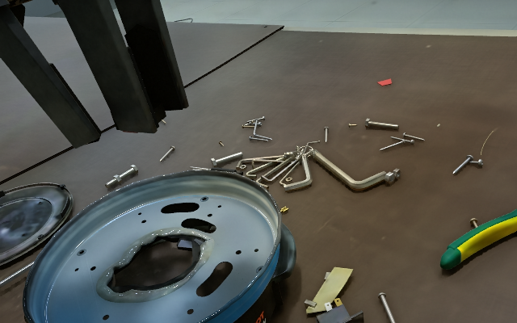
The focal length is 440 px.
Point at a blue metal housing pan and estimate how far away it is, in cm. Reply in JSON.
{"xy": [119, 240], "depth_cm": 46.4}
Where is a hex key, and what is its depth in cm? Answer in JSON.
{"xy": [305, 168], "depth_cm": 59.3}
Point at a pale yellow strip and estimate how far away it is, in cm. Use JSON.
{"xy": [325, 292], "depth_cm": 40.6}
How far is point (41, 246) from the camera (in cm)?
56.2
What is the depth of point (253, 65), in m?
1.01
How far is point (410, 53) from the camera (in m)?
0.86
